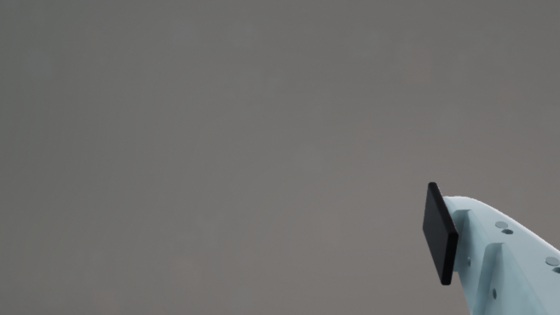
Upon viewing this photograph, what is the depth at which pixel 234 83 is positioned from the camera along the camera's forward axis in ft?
6.22

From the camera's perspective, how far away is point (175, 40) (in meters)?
1.84

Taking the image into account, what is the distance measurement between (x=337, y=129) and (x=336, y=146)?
57 mm

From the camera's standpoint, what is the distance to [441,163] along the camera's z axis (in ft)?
6.57

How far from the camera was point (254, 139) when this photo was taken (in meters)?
1.99

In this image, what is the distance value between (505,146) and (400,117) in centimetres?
35.1

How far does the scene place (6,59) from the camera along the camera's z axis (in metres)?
1.89

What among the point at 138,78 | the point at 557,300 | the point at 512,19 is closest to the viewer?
the point at 557,300

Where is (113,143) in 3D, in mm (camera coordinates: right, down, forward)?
(-533, -45, 2013)

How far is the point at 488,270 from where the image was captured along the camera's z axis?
0.09m

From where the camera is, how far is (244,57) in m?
1.85

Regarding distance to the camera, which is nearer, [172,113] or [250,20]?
[250,20]

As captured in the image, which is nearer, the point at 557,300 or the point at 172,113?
the point at 557,300

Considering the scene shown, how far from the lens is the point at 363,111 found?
192.6 centimetres

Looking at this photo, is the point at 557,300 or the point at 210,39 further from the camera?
the point at 210,39

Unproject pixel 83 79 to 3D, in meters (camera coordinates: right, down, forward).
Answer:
(-0.595, -0.237, 1.909)

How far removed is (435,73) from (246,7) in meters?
0.58

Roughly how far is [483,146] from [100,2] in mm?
1233

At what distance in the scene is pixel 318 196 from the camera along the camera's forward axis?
6.826ft

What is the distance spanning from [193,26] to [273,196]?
61.8cm

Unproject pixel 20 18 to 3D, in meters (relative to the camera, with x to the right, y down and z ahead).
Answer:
(-0.750, -0.404, 1.822)

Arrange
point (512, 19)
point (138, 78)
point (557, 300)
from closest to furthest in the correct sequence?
point (557, 300)
point (512, 19)
point (138, 78)

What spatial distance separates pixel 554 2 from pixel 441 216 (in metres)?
1.86
